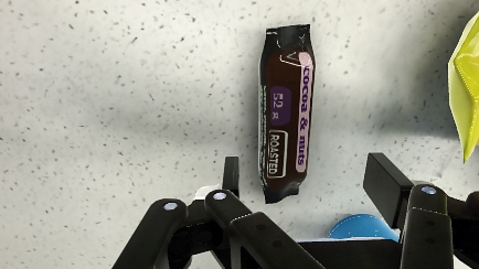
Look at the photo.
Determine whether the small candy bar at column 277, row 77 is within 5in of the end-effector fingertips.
yes
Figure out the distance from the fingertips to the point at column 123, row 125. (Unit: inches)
5.6
